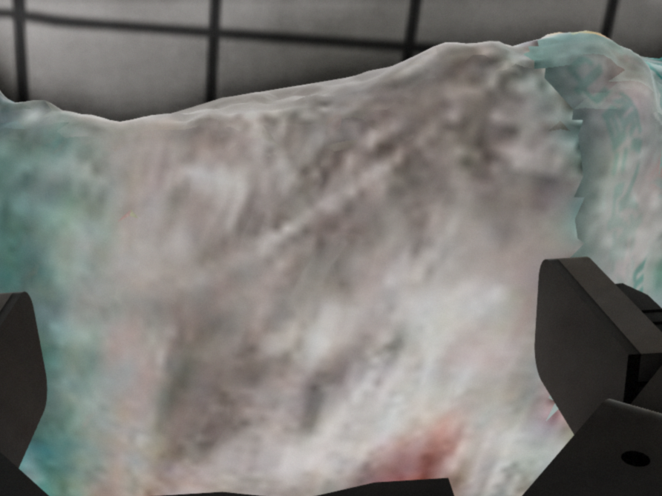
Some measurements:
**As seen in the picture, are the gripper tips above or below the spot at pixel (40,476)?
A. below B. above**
B

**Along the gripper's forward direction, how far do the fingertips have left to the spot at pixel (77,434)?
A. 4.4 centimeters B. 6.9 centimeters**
A

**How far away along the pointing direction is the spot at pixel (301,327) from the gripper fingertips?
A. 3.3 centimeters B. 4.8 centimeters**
A

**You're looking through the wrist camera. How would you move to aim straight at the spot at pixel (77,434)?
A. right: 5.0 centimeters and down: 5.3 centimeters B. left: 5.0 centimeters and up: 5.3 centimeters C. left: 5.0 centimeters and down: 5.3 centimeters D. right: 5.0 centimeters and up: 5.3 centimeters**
C

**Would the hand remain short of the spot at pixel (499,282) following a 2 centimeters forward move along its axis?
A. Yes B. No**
A

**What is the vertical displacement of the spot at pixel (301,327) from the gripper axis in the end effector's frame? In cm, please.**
Down: 1.9 centimeters

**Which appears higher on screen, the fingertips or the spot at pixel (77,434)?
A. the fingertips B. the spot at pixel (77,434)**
A

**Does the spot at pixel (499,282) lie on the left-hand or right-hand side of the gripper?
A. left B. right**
B

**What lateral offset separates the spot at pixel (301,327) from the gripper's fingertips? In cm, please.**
Right: 0.4 centimeters

